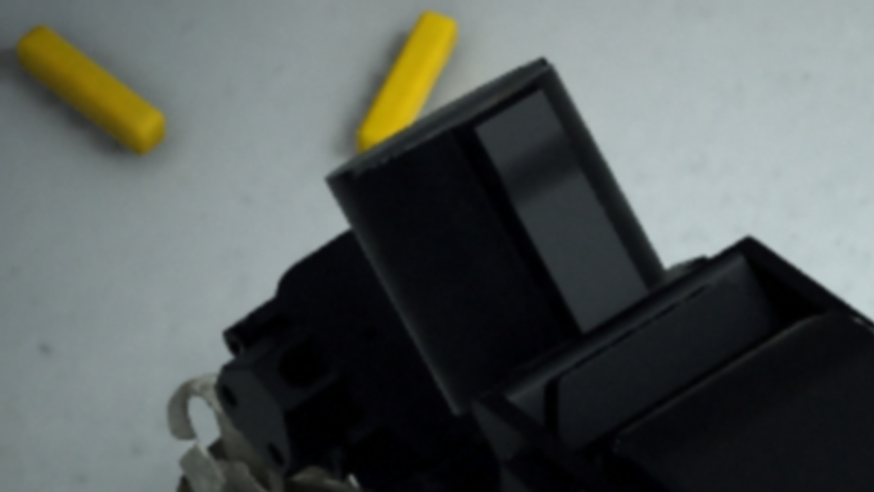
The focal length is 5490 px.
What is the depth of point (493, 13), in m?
1.662
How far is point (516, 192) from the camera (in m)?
1.187
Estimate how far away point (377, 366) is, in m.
1.276
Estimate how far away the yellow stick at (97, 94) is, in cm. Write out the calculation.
Real span ≈ 5.4 cm
Edge pixels: (21, 37), (159, 141)
Apparent span = √((159 - 21)² + (141 - 37)²) = 173 px
Distance from the camera = focal length · real span / apparent span = 5490 · 5.4 / 173 = 171.4 cm
